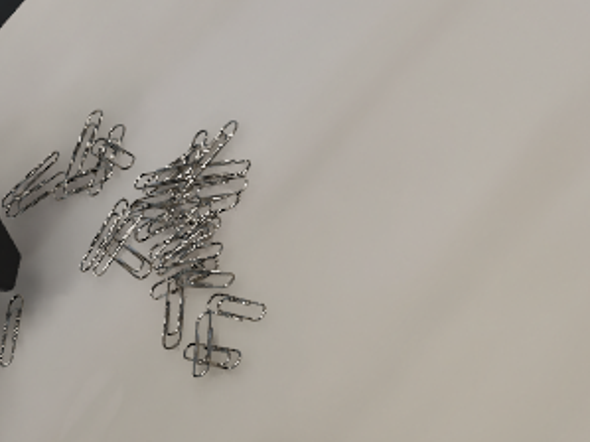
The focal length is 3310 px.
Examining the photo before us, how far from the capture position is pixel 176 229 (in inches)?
42.32

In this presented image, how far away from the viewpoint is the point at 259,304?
1029mm

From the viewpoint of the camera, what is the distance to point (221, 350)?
102.9 centimetres

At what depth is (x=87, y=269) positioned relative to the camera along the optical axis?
1098mm
